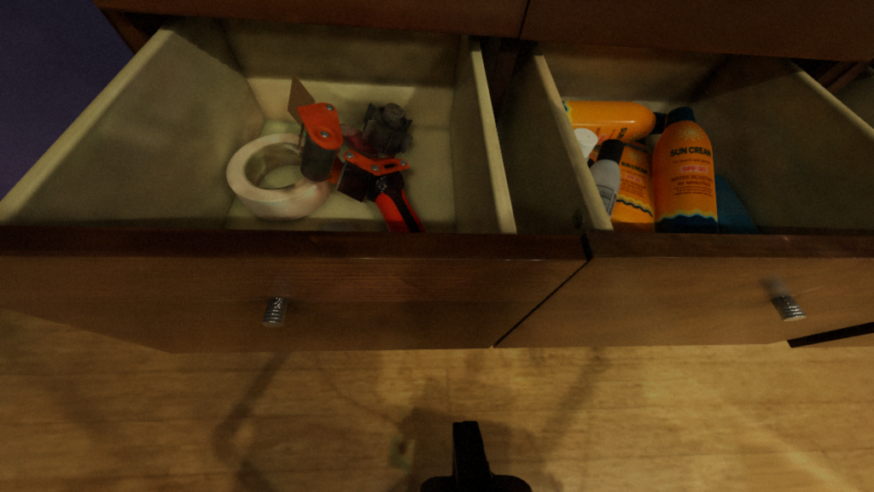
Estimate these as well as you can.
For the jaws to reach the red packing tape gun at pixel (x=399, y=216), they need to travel 0.053 m to the left, 0.129 m up and 0.187 m forward.
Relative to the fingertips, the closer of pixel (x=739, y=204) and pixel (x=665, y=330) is pixel (x=665, y=330).
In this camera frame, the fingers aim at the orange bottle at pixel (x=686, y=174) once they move up.
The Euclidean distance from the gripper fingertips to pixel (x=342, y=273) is 0.100 m.
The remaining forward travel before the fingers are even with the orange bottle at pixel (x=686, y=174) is 0.203 m.
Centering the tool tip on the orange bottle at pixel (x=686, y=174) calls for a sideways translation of 0.276 m to the right.
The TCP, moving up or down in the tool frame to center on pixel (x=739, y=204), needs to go 0.150 m up.
